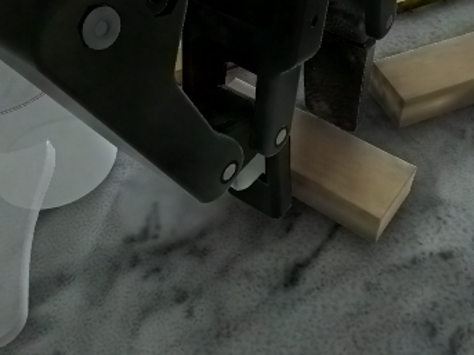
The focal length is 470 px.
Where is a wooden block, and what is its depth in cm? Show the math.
Location: (326, 173)
Edge pixels: (321, 212), (357, 138)
Size in pixels = √((357 - 321)² + (212 - 138)²) = 82 px
Real size ≈ 2.8 cm
Depth = focal length · real size / size in pixels = 470 · 2.8 / 82 = 16.0 cm
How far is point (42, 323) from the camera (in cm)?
13.7
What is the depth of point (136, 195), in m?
0.165
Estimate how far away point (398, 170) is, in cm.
14.9
